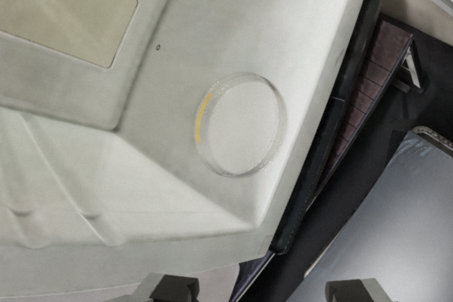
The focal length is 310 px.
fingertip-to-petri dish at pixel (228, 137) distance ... 7.4 in.
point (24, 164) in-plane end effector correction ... Left by 6.4 in, then up by 1.1 in.
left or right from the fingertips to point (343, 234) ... Right.
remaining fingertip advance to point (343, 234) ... 8.5 in.
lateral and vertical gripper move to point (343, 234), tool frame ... Right by 3.2 in, then down by 2.2 in.
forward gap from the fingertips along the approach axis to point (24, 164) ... 3.2 in.
